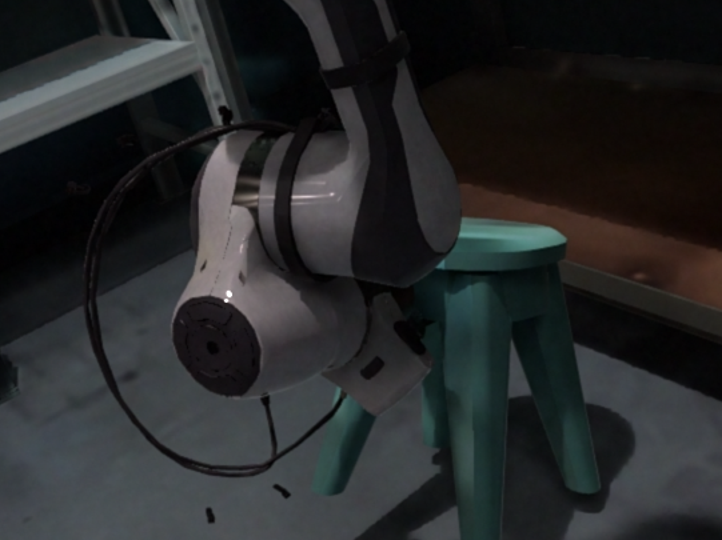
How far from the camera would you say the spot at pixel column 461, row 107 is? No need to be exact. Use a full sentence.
From the viewpoint of this photo, the spot at pixel column 461, row 107 is 1.8 m away.
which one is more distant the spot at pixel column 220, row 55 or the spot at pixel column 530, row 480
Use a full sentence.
As for the spot at pixel column 220, row 55 and the spot at pixel column 530, row 480, the farther away is the spot at pixel column 220, row 55.
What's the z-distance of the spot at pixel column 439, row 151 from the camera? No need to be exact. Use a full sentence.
From where the picture was taken, the spot at pixel column 439, row 151 is about 0.6 m away.
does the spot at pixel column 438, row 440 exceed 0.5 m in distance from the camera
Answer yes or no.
Yes.
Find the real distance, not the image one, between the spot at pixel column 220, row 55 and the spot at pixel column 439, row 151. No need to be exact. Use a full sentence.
The 3D distance between the spot at pixel column 220, row 55 and the spot at pixel column 439, row 151 comes to 1.1 m.
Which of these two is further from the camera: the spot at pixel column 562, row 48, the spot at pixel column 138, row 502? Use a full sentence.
From the camera's viewpoint, the farther of the spot at pixel column 562, row 48 and the spot at pixel column 138, row 502 is the spot at pixel column 562, row 48.
